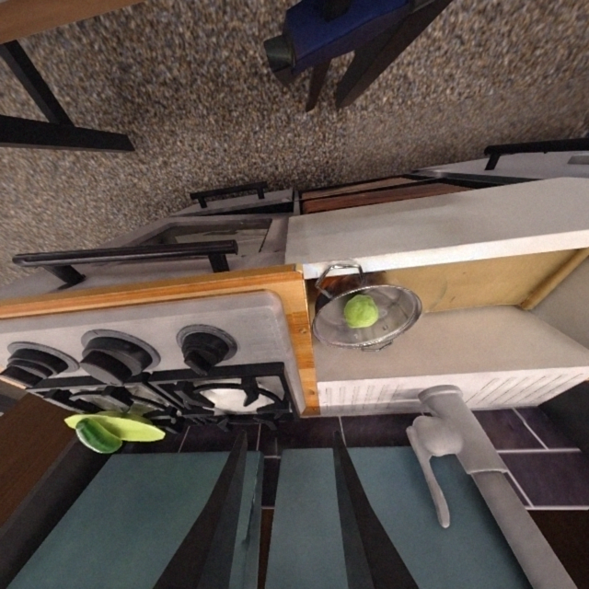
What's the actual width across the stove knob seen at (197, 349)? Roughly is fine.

About 3 centimetres

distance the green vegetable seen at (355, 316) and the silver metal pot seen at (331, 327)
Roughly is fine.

About 6 centimetres

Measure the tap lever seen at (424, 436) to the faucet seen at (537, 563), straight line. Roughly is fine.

About 8 centimetres

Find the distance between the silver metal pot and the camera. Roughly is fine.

About 20 centimetres

